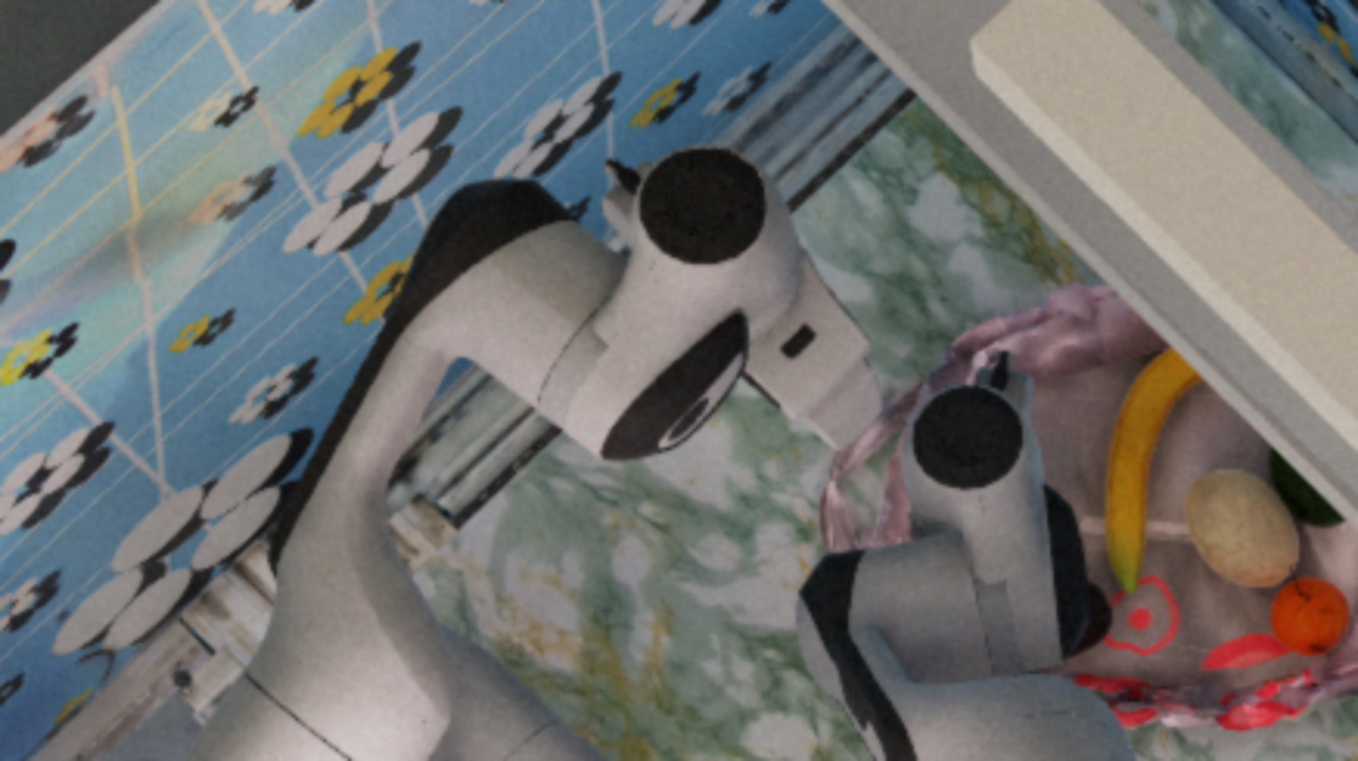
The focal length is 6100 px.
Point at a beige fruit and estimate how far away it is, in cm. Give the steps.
Pixel: (1216, 520)
Edges: (1214, 472), (1271, 586)
Span in the image = √((1271 − 1214)² + (586 − 472)²) = 127 px
Physical span ≈ 8.5 cm
Depth = focal length × physical span ÷ span in the image = 6100 × 8.5 ÷ 127 = 408.3 cm
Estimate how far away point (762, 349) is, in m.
3.437
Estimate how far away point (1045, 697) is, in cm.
358.8
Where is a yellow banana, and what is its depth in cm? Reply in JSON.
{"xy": [1142, 408], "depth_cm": 409.8}
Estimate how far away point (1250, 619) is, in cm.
409.8
